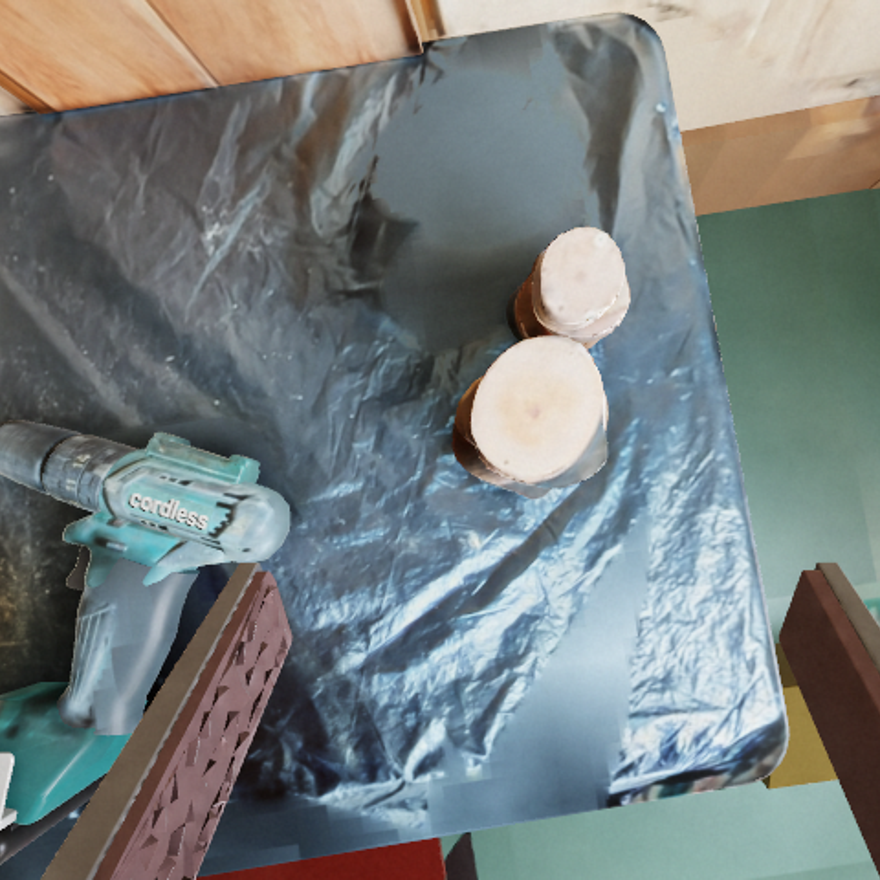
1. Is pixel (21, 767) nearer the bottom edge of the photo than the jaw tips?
Yes.
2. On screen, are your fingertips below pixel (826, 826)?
No.
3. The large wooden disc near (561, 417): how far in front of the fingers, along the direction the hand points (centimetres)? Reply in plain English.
The forward offset of the large wooden disc near (561, 417) from the gripper's fingertips along the gripper's axis is 22 cm.
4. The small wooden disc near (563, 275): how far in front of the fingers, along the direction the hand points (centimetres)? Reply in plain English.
The forward offset of the small wooden disc near (563, 275) from the gripper's fingertips along the gripper's axis is 25 cm.
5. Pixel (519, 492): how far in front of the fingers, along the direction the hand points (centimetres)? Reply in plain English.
The forward offset of pixel (519, 492) from the gripper's fingertips along the gripper's axis is 22 cm.
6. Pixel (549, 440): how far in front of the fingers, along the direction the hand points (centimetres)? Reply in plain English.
The forward offset of pixel (549, 440) from the gripper's fingertips along the gripper's axis is 21 cm.
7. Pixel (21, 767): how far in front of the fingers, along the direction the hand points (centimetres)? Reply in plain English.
The forward offset of pixel (21, 767) from the gripper's fingertips along the gripper's axis is 9 cm.
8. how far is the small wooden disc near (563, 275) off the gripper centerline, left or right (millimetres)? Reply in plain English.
The left-right offset of the small wooden disc near (563, 275) with respect to the end effector is 17 mm to the right.
